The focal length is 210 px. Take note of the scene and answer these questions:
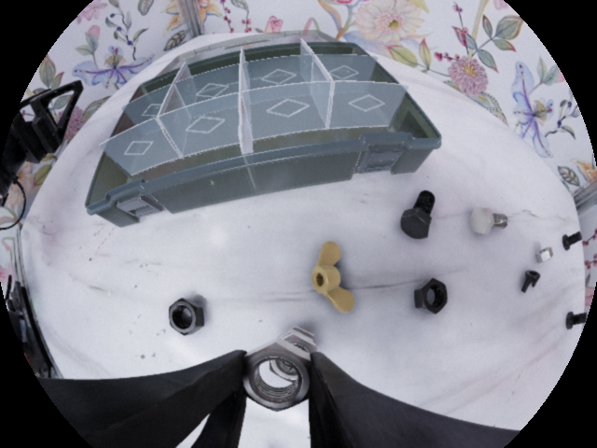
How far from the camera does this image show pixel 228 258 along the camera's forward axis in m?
0.145

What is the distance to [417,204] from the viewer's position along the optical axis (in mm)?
144

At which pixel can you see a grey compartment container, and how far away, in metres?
(329,130), 0.187 metres

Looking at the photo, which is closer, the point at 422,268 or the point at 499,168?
the point at 422,268

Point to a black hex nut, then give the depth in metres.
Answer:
(422, 300), 0.120 metres

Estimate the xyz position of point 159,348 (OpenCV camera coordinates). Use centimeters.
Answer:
(-10.7, 9.6, 11.7)

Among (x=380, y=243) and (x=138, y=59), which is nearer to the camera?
(x=380, y=243)

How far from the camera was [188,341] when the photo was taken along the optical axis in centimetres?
12.1

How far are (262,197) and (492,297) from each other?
0.229 meters

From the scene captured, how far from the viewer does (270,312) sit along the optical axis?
0.430 feet

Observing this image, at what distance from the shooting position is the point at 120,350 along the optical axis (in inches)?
4.39

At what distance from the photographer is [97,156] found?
0.200 metres

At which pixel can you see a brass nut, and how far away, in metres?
(324, 277), 0.122 metres

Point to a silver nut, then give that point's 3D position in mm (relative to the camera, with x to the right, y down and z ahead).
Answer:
(281,403), at (-6, 58, 50)

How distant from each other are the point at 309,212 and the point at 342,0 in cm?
45.1

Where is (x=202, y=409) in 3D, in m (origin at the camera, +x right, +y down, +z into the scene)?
(-0.019, 0.037, 0.027)

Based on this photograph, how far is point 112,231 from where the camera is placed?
15.4 cm

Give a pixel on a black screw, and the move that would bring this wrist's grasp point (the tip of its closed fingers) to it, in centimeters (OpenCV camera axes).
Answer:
(424, 203), offset (10.6, -6.9, 8.0)

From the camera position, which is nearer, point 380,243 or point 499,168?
point 380,243

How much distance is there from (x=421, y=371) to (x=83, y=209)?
1.285ft

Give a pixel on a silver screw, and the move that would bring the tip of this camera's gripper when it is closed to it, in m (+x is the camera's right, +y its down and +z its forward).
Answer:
(478, 218), offset (0.172, -0.057, 0.080)

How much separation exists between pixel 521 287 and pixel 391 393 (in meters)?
0.182

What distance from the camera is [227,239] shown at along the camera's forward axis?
0.495 feet
